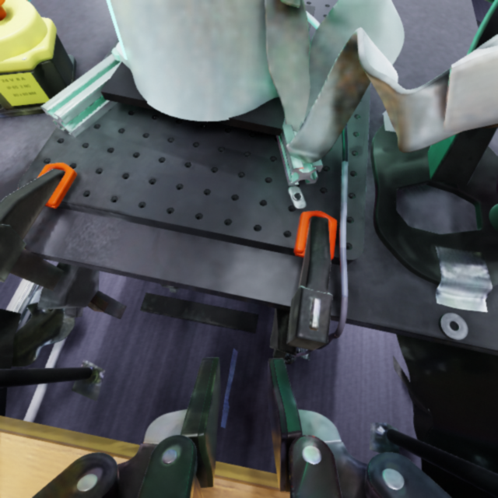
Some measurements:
What's the length of the vector from the washer located at [460, 332] to the clamp located at [314, 229]?
A: 0.14 m
B: 0.21 m
C: 0.31 m

A

For a 0.05 m opening, is the washer located at [460, 332] narrow enough?
A: No
B: Yes

B

